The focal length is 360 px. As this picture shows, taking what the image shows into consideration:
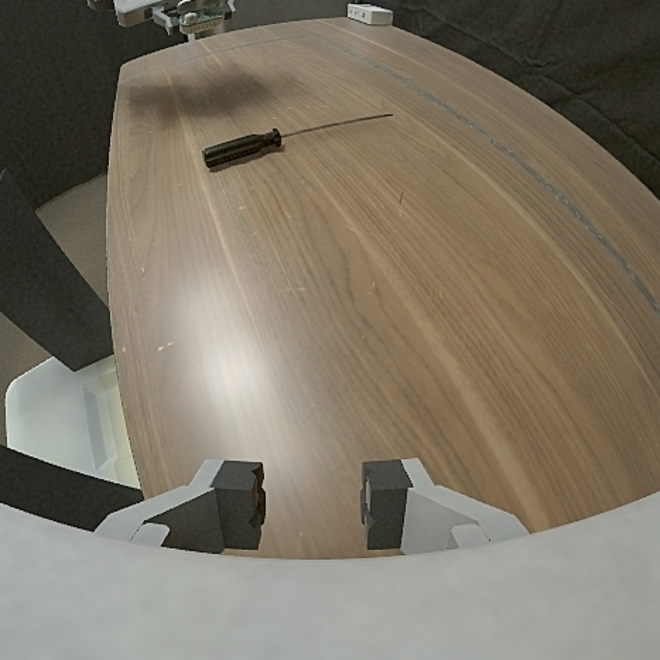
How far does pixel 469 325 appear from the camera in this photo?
9.84 inches

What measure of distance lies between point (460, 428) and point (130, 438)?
21.5 cm

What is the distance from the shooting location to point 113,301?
10.21 inches

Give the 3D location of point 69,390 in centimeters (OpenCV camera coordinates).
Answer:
(-66.4, 15.2, 73.7)

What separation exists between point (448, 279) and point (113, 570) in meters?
0.278

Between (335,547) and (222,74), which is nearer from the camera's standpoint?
(335,547)

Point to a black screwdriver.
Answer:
(209, 153)

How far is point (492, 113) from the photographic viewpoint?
44.1cm

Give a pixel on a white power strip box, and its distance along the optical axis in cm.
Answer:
(356, 14), 74.3 cm

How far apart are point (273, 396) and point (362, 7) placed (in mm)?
1066

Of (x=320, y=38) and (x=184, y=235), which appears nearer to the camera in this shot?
(x=184, y=235)

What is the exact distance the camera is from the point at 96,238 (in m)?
1.525

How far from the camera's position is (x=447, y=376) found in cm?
23.0

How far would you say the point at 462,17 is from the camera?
56.8 centimetres

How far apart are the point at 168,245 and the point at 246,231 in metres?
0.072

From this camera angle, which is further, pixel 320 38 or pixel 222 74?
pixel 320 38

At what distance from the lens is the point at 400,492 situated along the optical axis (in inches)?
2.80

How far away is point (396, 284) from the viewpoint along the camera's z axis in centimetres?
26.7

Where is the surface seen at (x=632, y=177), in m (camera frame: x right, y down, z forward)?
(0.488, -0.248, 0.395)
